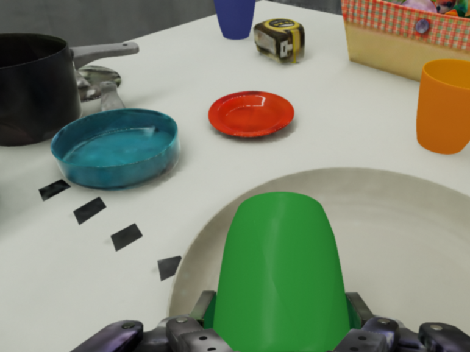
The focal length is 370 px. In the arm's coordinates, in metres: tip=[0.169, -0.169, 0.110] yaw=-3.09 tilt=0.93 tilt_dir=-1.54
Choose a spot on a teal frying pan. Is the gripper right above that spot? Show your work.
Teal frying pan: pixel (111, 159)
Spot straight below the gripper: (278, 338)
Offset right in the picture ~ -0.164 m
Offset up in the picture ~ 0.194 m
Picture right, in the arm's axes = (cos(yaw), sin(yaw)) = (cos(-3.09), sin(-3.09)) = (-0.999, -0.052)
Picture up, in the arm's axes = (-sin(yaw), cos(yaw)) = (0.052, -0.999)
Move = offset right * picture right + offset up * picture up = -0.164 * (-0.999, -0.052) + 0.194 * (0.052, -0.999) = (0.174, -0.185) m
Goal = tip + move = (0.169, -0.169) + (0.174, -0.185) = (0.343, -0.354) m
Length of the move = sqrt(0.174**2 + (-0.185)**2) = 0.254 m
Lined up (within 0.02 m)? 0.254 >= 0.02, so no
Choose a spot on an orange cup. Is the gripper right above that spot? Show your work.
Orange cup: pixel (443, 104)
Spot straight below the gripper: (278, 338)
Offset right in the picture ~ 0.158 m
Offset up in the picture ~ 0.219 m
Picture right, in the arm's axes = (cos(yaw), sin(yaw)) = (cos(-3.09), sin(-3.09)) = (-0.999, -0.052)
Picture up, in the arm's axes = (-sin(yaw), cos(yaw)) = (0.052, -0.999)
Move = offset right * picture right + offset up * picture up = 0.158 * (-0.999, -0.052) + 0.219 * (0.052, -0.999) = (-0.146, -0.227) m
Goal = tip + move = (0.169, -0.169) + (-0.146, -0.227) = (0.023, -0.396) m
Length of the move = sqrt((-0.146)**2 + (-0.227)**2) = 0.270 m
Lined up (within 0.02 m)? 0.270 >= 0.02, so no
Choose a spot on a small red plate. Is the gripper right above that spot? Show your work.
Small red plate: pixel (231, 108)
Spot straight below the gripper: (278, 338)
Offset right in the picture ~ -0.056 m
Offset up in the picture ~ 0.305 m
Picture right, in the arm's axes = (cos(yaw), sin(yaw)) = (cos(-3.09), sin(-3.09)) = (-0.999, -0.052)
Picture up, in the arm's axes = (-sin(yaw), cos(yaw)) = (0.052, -0.999)
Move = offset right * picture right + offset up * picture up = -0.056 * (-0.999, -0.052) + 0.305 * (0.052, -0.999) = (0.072, -0.302) m
Goal = tip + move = (0.169, -0.169) + (0.072, -0.302) = (0.241, -0.471) m
Length of the move = sqrt(0.072**2 + (-0.302)**2) = 0.310 m
Lined up (within 0.02 m)? 0.310 >= 0.02, so no
